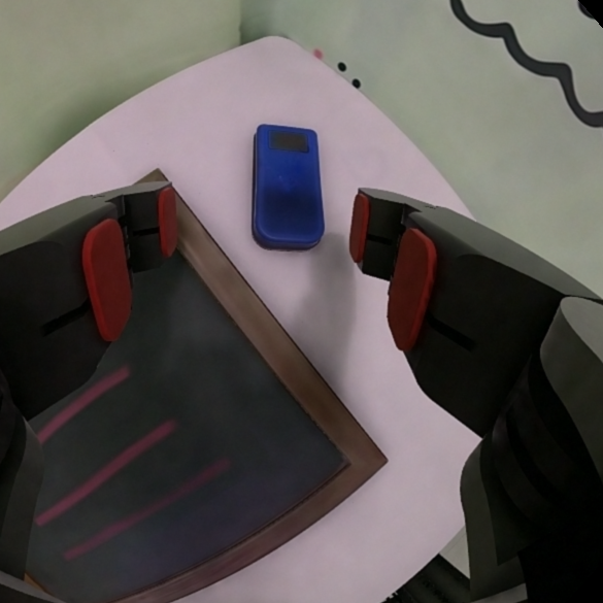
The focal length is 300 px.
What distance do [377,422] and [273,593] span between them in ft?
0.671

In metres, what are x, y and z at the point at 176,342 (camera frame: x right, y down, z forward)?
(-0.086, 0.029, 0.191)

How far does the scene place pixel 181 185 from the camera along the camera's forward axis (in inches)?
8.47

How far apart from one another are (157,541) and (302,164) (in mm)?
332

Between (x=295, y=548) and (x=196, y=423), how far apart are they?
154 mm

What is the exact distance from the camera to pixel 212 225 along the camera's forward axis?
0.714 feet

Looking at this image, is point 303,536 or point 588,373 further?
point 303,536

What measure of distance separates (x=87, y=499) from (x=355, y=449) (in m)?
0.220

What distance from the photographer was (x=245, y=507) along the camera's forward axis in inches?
7.35

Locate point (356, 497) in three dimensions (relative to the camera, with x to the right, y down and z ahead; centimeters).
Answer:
(5.3, 17.2, 22.0)

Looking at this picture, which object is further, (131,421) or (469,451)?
(469,451)

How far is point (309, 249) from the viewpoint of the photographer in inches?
9.07

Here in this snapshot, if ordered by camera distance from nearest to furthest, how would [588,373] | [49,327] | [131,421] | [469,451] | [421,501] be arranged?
[588,373]
[49,327]
[131,421]
[421,501]
[469,451]

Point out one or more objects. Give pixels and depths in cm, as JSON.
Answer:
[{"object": "blue chalkboard eraser", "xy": [297, 222], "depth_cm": 21.3}]

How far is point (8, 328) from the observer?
0.132 feet

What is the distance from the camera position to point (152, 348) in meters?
0.186

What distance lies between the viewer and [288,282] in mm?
227

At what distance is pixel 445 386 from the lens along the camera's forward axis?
69 mm
